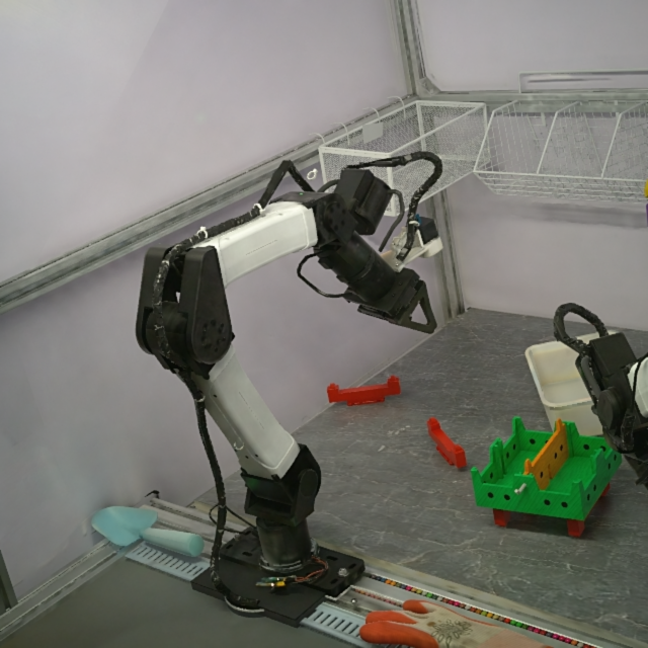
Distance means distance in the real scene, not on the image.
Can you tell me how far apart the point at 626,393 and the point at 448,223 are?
1044 millimetres

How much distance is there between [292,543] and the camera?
1.550 meters

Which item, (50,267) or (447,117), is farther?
(447,117)

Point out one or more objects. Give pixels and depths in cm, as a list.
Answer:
- green box (595,458): 151.8 cm
- white mesh basket (371,135): 204.5 cm
- orange divider (541,470): 155.2 cm
- light blue shovel (138,521): 173.7 cm
- long white wire basket (636,180): 177.0 cm

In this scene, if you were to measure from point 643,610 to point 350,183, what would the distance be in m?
0.624

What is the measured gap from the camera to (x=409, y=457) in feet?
5.897

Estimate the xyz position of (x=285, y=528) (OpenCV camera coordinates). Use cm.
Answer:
(-4.8, 24.9, 154.2)

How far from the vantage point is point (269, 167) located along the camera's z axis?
1886 millimetres

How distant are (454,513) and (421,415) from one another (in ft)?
0.966

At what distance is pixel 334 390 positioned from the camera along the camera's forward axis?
1976 mm

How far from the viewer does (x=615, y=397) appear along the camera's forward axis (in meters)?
1.236

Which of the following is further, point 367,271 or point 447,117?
point 447,117

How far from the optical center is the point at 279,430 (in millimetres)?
1511

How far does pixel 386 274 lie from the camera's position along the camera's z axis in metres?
1.627

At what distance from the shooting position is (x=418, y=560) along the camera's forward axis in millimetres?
1552

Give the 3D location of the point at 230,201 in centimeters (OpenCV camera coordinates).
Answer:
(-13.6, -17.7, 183.4)

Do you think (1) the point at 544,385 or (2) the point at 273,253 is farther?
(1) the point at 544,385

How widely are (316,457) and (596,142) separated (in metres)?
0.661
